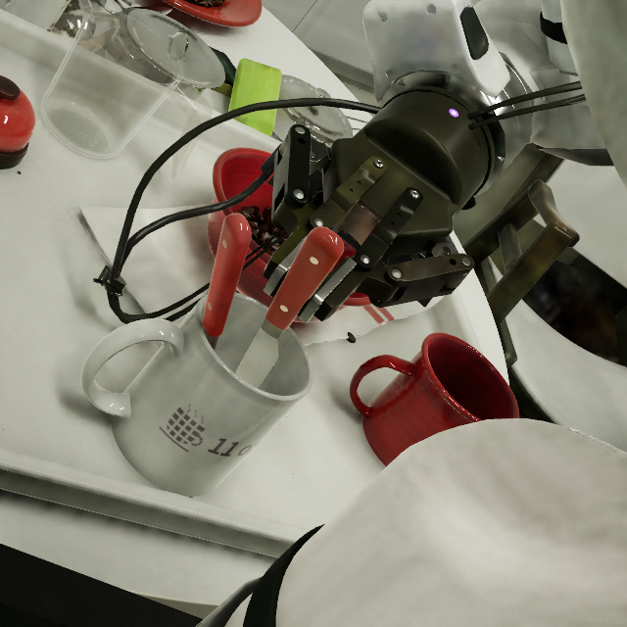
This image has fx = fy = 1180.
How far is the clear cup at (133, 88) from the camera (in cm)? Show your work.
True span ≈ 10.3 cm
Edges: (108, 158), (154, 32)
Span in pixels = √((154 - 108)² + (158 - 32)²) = 134 px
Distance from the camera = focal length × true span / span in pixels = 1180 × 10.3 / 134 = 90.7 cm
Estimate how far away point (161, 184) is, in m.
0.927
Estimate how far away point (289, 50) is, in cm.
130.2
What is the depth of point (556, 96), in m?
0.732
